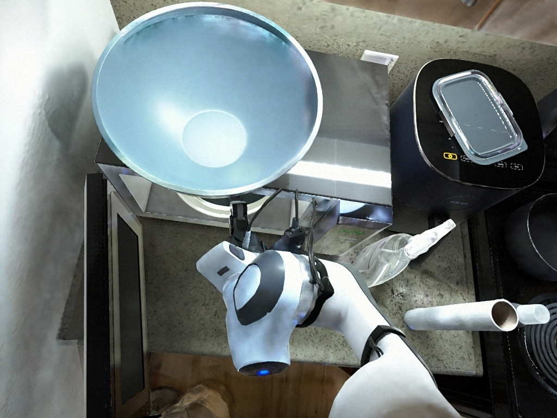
Report the depth value at the blue bowl located at column 161, row 115. [m] 0.554 m.
What's the depth to the white tube located at column 468, row 318 (m)? 0.603 m.
Distance of the blue bowl located at column 161, row 115 relative to the white tube located at column 468, row 318 (m)? 0.607 m.
I wonder if pixel column 286, row 367 is further away from the camera than the clear lunch box lid located at column 482, row 134. True or false? False.
What is the distance between pixel column 348, row 91 and the clear lunch box lid located at column 482, row 134, measured point to point (m)? 0.255 m.
distance from pixel column 90, row 388 to pixel column 163, row 28 (m)? 0.491 m.
